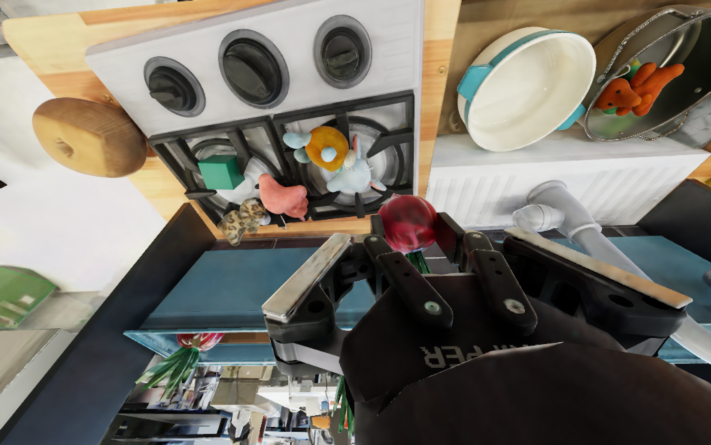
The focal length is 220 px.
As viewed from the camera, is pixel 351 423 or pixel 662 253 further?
pixel 662 253

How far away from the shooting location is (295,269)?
282 mm

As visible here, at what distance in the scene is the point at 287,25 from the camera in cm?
17.9

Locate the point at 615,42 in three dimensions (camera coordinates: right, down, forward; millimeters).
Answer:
(281, -194, 243)

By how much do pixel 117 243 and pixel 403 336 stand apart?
6.001 feet

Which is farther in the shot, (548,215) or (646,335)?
(548,215)

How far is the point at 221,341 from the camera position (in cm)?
29.3

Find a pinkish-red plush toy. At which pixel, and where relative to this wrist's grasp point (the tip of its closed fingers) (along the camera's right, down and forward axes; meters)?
[283,198], offset (-0.113, -0.025, 0.061)

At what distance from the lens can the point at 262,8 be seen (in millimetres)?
177

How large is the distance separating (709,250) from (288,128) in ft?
1.69

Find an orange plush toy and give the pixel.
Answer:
(621, 96)

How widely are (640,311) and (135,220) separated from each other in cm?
163.3

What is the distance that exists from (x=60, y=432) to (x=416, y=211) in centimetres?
33.4

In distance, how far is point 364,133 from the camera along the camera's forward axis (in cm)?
23.7

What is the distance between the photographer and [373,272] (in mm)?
125

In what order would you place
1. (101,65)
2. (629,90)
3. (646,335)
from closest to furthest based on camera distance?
1. (646,335)
2. (101,65)
3. (629,90)

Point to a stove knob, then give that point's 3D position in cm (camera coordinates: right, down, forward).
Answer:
[243, 67], at (-9.0, -12.5, 18.1)

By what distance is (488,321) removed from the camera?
0.238 feet

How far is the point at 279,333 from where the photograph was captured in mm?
73

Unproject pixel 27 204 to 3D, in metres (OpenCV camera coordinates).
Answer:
(-1.588, -0.086, 1.087)
